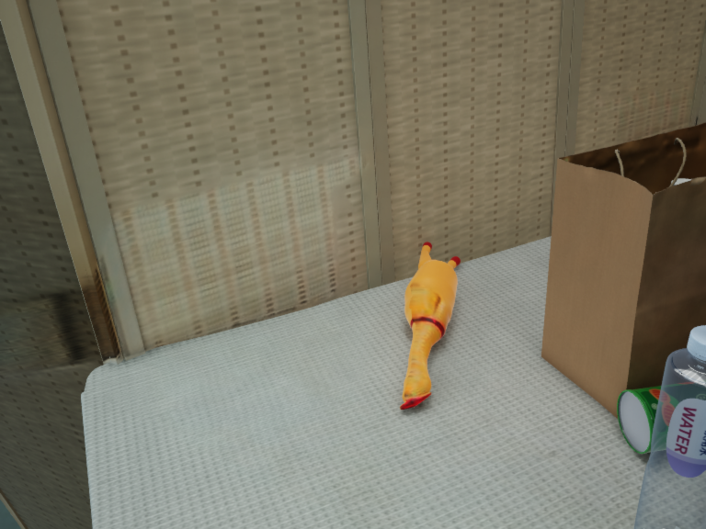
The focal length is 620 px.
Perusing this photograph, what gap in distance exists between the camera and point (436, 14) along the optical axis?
1.02 metres

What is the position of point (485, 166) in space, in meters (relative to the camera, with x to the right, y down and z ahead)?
(0.258, -0.190, 1.197)

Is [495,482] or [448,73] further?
[448,73]

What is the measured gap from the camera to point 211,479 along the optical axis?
678 mm

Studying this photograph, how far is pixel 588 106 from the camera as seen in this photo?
129.3 cm

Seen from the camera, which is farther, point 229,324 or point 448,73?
point 448,73

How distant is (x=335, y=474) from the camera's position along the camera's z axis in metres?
0.67

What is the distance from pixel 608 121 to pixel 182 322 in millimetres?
992

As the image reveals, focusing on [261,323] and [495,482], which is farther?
[261,323]

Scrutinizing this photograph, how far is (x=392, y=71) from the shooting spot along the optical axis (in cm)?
101.1

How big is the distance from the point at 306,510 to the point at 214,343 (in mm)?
362

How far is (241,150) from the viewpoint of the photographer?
2.959 ft

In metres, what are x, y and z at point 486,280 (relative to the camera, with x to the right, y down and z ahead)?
(0.228, 0.027, 1.051)

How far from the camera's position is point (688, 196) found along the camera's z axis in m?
0.62

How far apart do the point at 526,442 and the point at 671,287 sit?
0.761ft

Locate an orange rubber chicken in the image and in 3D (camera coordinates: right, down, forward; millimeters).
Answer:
(436,292), at (120, 40, 891)

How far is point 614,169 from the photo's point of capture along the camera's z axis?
76.3 centimetres

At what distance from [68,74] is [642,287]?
691 millimetres
